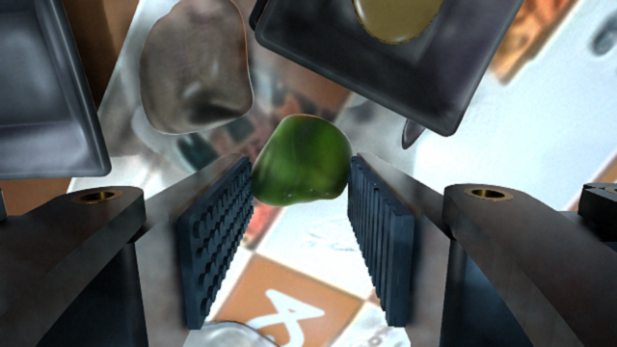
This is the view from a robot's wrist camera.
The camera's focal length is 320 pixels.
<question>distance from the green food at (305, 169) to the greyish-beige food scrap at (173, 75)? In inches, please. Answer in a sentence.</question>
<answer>The distance is about 2.3 inches.</answer>
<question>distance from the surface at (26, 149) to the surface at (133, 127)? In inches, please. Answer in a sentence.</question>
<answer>The distance is about 1.3 inches.</answer>
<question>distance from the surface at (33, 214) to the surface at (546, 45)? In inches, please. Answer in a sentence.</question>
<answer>The distance is about 6.8 inches.</answer>
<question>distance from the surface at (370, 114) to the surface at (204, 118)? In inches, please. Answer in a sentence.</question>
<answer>The distance is about 2.7 inches.</answer>
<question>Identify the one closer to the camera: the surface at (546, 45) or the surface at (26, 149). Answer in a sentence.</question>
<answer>The surface at (26, 149) is nearer.</answer>
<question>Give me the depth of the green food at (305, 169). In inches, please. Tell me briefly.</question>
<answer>About 3.9 inches.</answer>
